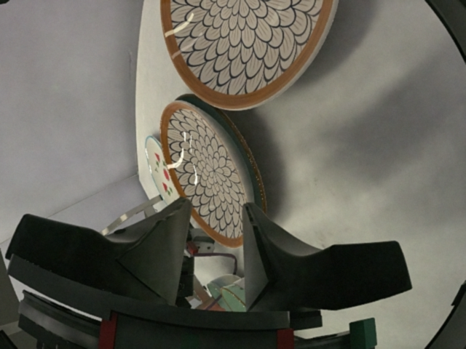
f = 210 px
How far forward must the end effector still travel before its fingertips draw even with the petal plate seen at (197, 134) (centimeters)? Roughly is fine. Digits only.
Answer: 14
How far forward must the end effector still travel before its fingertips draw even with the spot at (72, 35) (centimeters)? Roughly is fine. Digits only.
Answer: 30
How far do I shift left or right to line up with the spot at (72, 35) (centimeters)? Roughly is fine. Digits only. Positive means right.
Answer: -32
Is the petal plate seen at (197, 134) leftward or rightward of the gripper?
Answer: left
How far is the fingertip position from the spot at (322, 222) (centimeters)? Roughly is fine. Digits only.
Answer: 11
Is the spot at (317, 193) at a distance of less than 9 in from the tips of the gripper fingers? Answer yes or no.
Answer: Yes.
